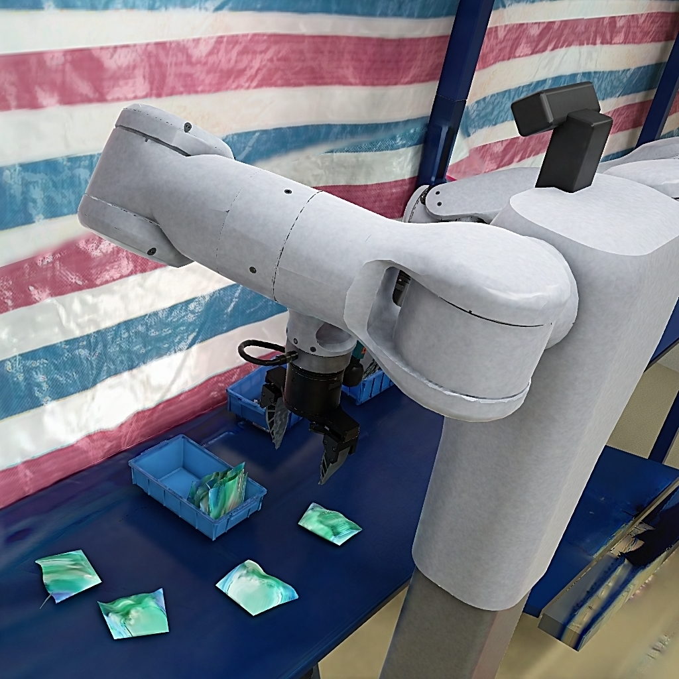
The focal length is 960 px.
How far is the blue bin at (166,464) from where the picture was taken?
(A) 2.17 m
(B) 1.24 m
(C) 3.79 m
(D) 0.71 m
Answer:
(B)
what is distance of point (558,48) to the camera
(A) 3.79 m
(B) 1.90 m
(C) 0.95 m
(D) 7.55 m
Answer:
(B)
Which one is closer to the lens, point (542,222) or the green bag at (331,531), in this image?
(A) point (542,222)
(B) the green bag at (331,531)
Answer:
(A)
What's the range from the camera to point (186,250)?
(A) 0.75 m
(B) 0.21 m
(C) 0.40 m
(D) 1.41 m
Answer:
(A)
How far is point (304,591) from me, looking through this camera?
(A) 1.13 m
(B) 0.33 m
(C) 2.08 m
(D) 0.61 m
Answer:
(A)
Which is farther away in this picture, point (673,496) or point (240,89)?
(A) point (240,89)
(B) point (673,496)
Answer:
(B)
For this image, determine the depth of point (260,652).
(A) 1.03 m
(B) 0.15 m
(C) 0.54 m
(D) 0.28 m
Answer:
(A)
